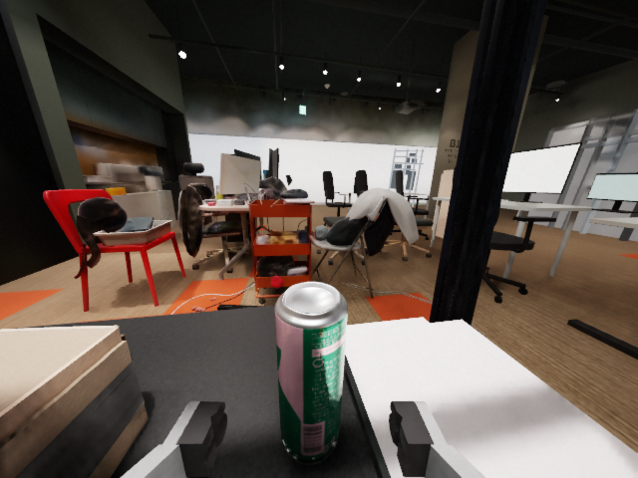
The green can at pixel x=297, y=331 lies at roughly 0.12 m from the camera.
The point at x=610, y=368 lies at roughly 1.05 m from the camera.
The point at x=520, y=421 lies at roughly 0.19 m from the camera.
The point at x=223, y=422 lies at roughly 0.09 m from the camera.
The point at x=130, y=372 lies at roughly 0.16 m from the camera.
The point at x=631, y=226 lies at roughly 1.08 m from the camera.
